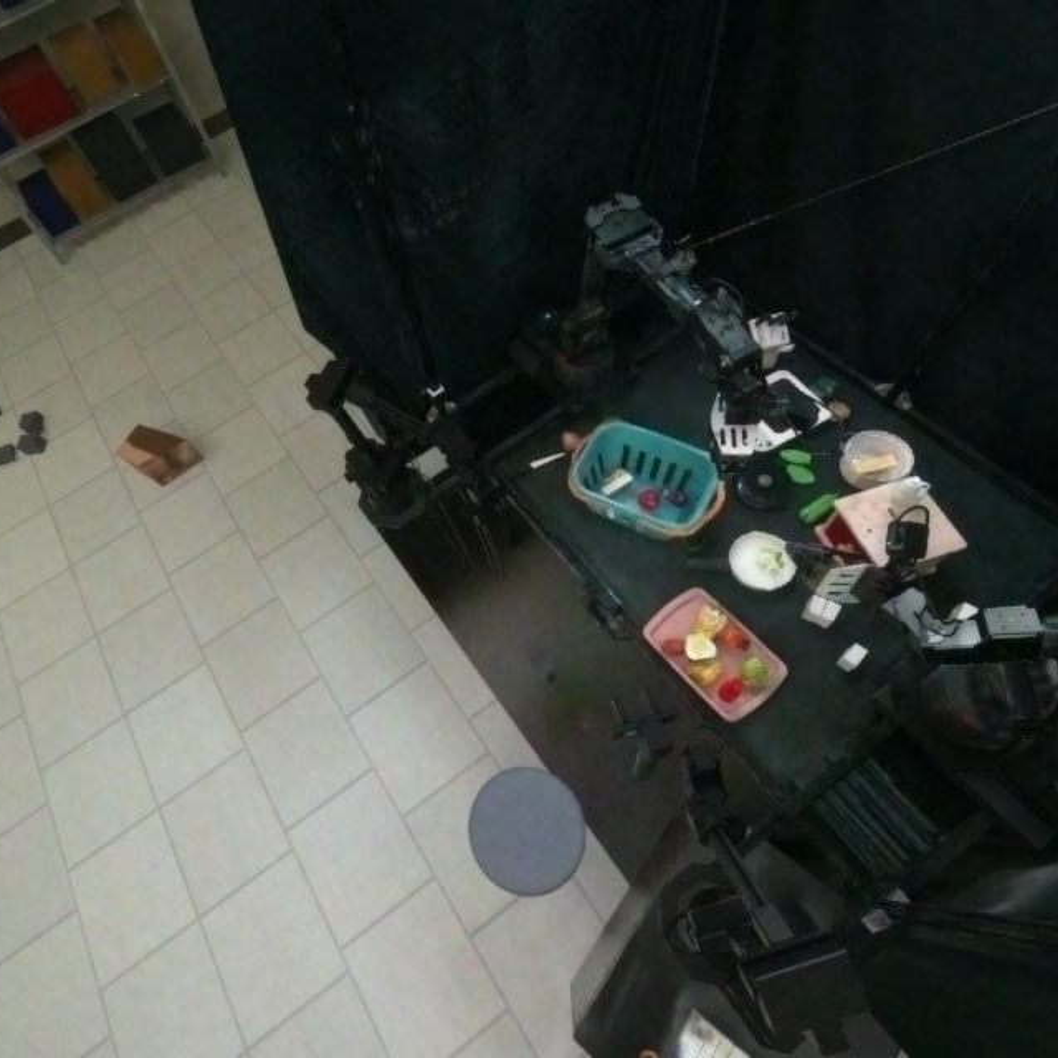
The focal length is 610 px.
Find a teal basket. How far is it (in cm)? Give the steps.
Pixel: (685, 457)
Endpoints: (573, 452), (718, 510)
Apparent size = √((718 - 573)² + (510 - 452)²) = 156 px
True size ≈ 28.9 cm
Depth = focal length × true size / apparent size = 610 × 28.9 / 156 = 113.0 cm
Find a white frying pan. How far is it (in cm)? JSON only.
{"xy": [744, 548], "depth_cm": 119.6}
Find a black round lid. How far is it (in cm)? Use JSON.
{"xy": [779, 488], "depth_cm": 122.5}
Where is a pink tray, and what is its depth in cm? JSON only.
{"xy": [676, 625], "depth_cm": 114.9}
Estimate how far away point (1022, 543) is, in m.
1.121
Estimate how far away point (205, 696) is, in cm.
204.7
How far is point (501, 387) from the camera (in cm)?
148.2
